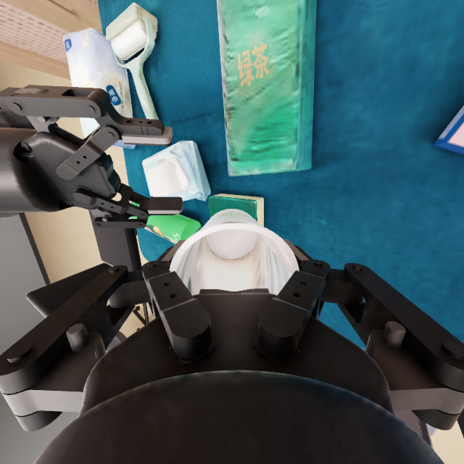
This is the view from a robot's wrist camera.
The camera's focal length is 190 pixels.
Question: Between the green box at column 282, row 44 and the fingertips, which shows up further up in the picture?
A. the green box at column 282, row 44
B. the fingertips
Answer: A

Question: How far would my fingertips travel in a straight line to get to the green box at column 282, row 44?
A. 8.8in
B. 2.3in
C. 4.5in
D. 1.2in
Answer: A

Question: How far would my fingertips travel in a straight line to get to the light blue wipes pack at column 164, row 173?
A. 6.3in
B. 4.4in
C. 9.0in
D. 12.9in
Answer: D

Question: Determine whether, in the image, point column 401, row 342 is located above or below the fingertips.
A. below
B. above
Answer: A

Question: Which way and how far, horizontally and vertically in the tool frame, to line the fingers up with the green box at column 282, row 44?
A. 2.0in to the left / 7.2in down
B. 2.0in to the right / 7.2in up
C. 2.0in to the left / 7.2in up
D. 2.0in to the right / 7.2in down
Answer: B

